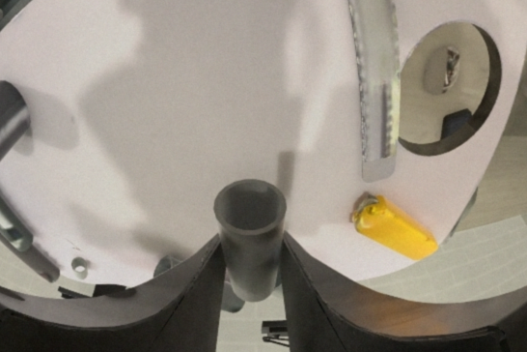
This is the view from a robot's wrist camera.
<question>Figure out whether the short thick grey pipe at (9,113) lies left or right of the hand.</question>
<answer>It's left for the short thick grey pipe at (9,113).</answer>
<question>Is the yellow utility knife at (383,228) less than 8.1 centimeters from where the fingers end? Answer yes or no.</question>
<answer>No</answer>
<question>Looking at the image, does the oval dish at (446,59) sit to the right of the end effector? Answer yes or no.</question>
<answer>Yes</answer>
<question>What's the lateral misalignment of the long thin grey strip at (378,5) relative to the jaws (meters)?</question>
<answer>My estimate is 0.050 meters to the right.</answer>
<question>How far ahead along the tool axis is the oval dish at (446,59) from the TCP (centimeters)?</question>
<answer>About 27.9 centimeters along the axis.</answer>
